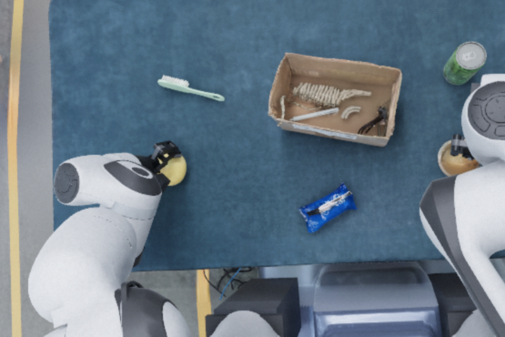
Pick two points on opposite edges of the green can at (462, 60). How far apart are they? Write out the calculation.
Physical span ≈ 5.7 cm
Endpoints: (454, 52), (474, 73)
Span in pixels = √((474 - 454)² + (73 - 52)²) = 29 px
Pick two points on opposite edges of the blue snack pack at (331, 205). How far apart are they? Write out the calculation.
Physical span ≈ 11.5 cm
Endpoints: (304, 220), (352, 194)
Span in pixels = √((352 - 304)² + (220 - 194)²) = 55 px
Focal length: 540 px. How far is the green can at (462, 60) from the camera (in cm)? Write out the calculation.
Distance from the camera = focal length · physical span / span in pixels = 540 · 5.7 / 29 = 106.1 cm
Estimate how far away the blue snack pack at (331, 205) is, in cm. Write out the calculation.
Distance from the camera = focal length · physical span / span in pixels = 540 · 11.5 / 55 = 112.9 cm
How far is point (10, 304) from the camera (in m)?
2.110
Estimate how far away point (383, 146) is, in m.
1.140
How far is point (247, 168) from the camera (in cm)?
121.4
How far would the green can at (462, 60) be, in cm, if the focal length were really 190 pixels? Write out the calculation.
Distance from the camera = focal length · physical span / span in pixels = 190 · 5.7 / 29 = 37.3 cm
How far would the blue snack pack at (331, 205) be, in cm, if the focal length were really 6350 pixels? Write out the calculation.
Distance from the camera = focal length · physical span / span in pixels = 6350 · 11.5 / 55 = 1327.7 cm
